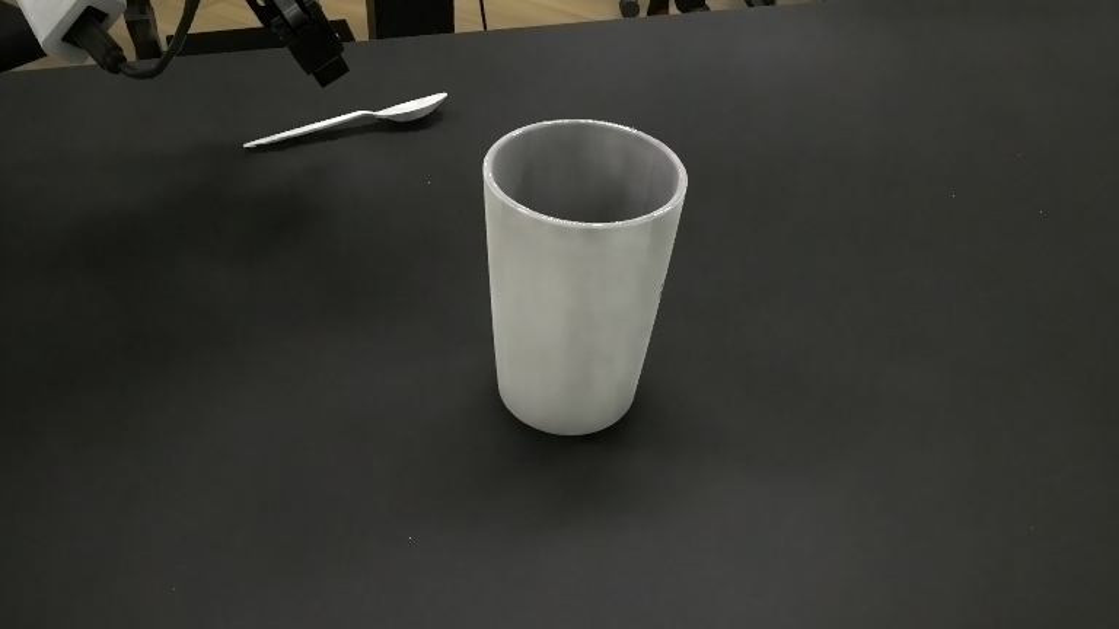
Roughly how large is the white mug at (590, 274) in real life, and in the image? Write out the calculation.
True size ≈ 14.5 cm
Opposite edges: (582, 119), (599, 430)
Apparent size = √((599 - 582)² + (430 - 119)²) = 311 px
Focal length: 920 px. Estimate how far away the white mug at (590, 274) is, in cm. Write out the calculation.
Depth = focal length × true size / apparent size = 920 × 14.5 / 311 = 42.9 cm
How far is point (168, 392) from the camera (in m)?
0.447
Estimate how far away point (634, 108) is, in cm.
69.4
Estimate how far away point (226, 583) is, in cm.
36.9
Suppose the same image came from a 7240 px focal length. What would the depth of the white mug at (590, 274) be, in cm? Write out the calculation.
Depth = focal length × true size / apparent size = 7240 × 14.5 / 311 = 337.6 cm
